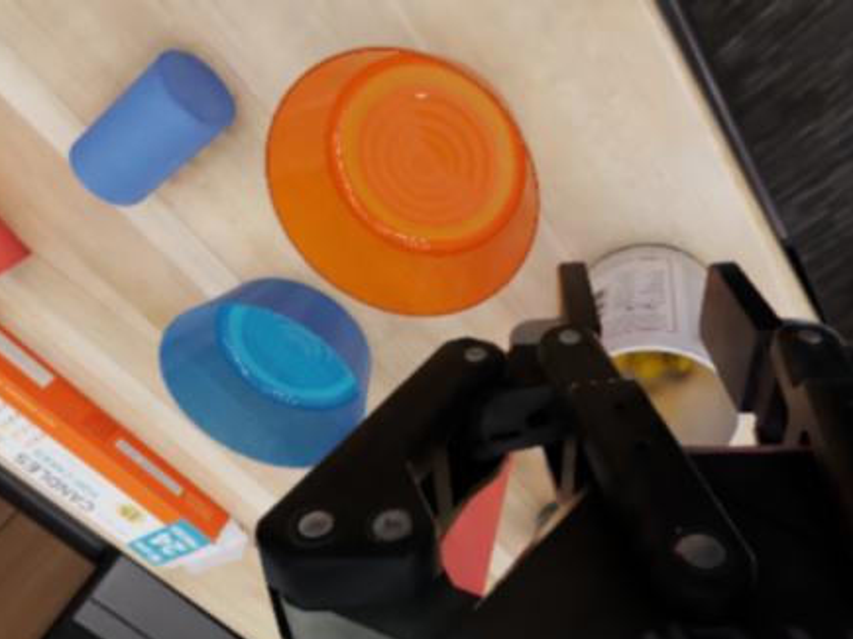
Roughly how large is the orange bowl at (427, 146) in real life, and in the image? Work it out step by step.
Actual size: about 12.1 cm
Edges: (267, 181), (538, 181)
Apparent size = 538 - 267 = 271 px
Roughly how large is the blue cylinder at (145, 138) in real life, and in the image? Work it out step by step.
Actual size: about 8.3 cm
Edges: (92, 192), (213, 71)
Apparent size = sqrt((213 - 92)^2 + (192 - 71)^2) = 171 px
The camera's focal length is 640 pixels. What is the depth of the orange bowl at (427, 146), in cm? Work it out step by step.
Distance from the camera = focal length * actual size / apparent size = 640 * 12.1 / 271 = 28.6 cm
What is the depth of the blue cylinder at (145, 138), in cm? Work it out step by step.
Distance from the camera = focal length * actual size / apparent size = 640 * 8.3 / 171 = 31.1 cm
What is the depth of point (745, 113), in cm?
120.9
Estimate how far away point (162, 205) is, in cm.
35.4
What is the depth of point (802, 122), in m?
1.201
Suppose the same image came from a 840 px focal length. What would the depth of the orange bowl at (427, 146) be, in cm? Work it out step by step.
Distance from the camera = focal length * actual size / apparent size = 840 * 12.1 / 271 = 37.5 cm
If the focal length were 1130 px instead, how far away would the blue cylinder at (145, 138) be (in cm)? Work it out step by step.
Distance from the camera = focal length * actual size / apparent size = 1130 * 8.3 / 171 = 54.8 cm
